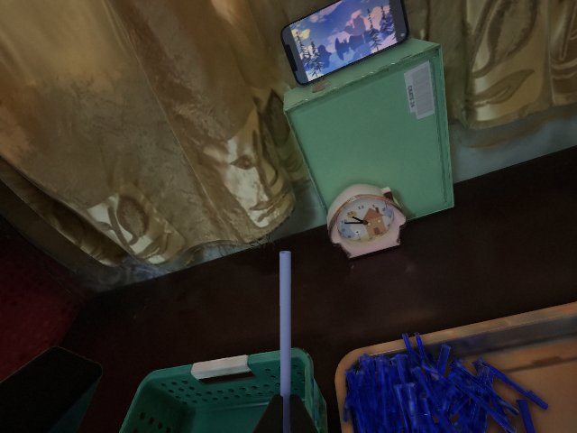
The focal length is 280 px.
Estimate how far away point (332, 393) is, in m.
0.320
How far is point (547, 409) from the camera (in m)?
0.243
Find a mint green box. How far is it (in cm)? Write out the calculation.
Location: (387, 136)
Endpoints: (293, 138), (448, 126)
Size in pixels = √((448 - 293)² + (138 - 126)²) = 155 px
Actual size ≈ 21.0 cm
Distance = focal length × actual size / size in pixels = 280 × 21.0 / 155 = 37.9 cm
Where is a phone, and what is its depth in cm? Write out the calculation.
Location: (343, 26)
Endpoints: (287, 57), (404, 6)
Size in pixels = √((404 - 287)² + (57 - 6)²) = 128 px
Actual size ≈ 16.4 cm
Distance = focal length × actual size / size in pixels = 280 × 16.4 / 128 = 35.9 cm
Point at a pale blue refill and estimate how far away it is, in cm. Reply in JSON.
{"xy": [284, 379], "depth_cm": 8.6}
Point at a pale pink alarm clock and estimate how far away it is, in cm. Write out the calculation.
Location: (357, 209)
Endpoints: (328, 227), (401, 207)
Size in pixels = √((401 - 328)² + (227 - 207)²) = 76 px
Actual size ≈ 10.8 cm
Distance = focal length × actual size / size in pixels = 280 × 10.8 / 76 = 39.8 cm
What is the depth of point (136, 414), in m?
0.311
